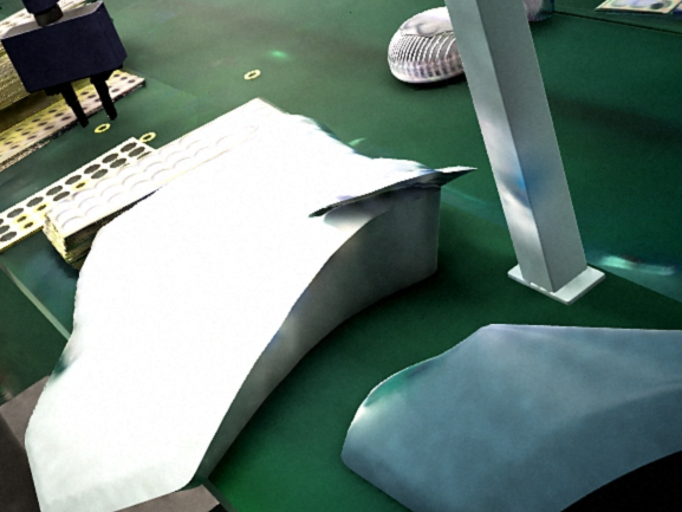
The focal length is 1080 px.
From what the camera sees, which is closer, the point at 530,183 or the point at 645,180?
the point at 530,183

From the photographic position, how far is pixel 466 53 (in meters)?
0.81

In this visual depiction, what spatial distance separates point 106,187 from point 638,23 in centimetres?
65.4

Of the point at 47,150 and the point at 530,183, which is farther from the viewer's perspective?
the point at 47,150

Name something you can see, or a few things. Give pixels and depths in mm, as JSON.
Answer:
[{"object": "off-white punched card", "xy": [25, 134], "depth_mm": 1600}]

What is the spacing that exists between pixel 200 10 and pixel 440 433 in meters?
1.28

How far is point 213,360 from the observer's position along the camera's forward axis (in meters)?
0.88

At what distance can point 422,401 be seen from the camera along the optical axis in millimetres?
792

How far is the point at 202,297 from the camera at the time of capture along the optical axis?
0.96 meters

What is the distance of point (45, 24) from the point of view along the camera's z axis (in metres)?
1.44

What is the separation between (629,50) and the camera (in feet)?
4.03

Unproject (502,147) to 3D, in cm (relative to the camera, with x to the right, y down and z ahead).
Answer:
(12.6, -8.4, 83.5)

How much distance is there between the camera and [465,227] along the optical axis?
1.03 metres

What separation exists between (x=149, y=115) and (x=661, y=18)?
70.4 cm

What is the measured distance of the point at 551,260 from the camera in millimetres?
880

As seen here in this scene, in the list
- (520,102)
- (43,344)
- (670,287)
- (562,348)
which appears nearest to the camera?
(562,348)

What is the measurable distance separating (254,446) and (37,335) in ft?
6.20

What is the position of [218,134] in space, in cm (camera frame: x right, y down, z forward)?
(-14.5, -14.4, 126.8)
